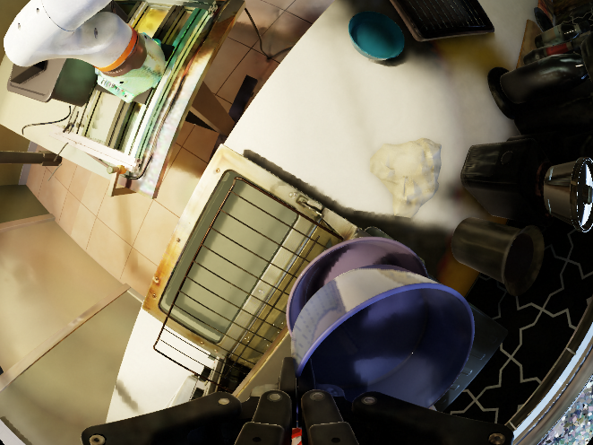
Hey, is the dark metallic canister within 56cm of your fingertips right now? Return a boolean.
true

